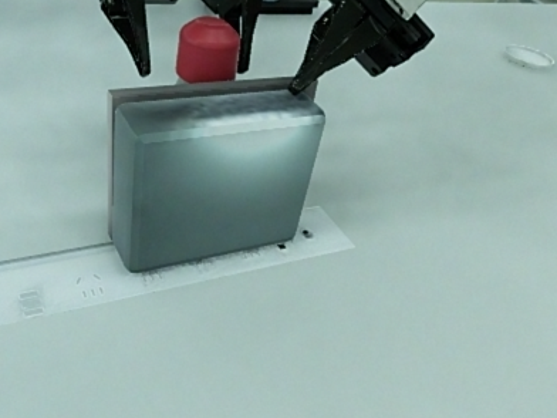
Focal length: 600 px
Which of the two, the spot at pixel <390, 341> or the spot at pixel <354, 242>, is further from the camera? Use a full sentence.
Seen from the camera, of the spot at pixel <390, 341> and the spot at pixel <354, 242> the further one is the spot at pixel <354, 242>.
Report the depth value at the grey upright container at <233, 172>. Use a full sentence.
Along the camera's viewing axis, the grey upright container at <233, 172> is 44.5 cm out.
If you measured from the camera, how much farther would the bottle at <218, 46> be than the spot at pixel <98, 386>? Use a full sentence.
Along the optical axis, the bottle at <218, 46> is offset behind the spot at pixel <98, 386> by 7.8 cm.
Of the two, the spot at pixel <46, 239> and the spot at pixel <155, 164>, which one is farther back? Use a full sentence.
Between the spot at pixel <155, 164> and the spot at pixel <46, 239>, the one that lies farther from the camera is the spot at pixel <46, 239>.
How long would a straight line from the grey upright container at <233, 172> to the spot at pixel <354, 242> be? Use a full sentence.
Taking depth into account, the grey upright container at <233, 172> and the spot at pixel <354, 242> are 15.8 cm apart.
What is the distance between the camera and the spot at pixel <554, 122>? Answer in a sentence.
The camera's distance to the spot at pixel <554, 122> comes out to 85.5 cm.
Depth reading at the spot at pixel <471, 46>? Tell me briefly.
The spot at pixel <471, 46> sits 105.8 cm from the camera.
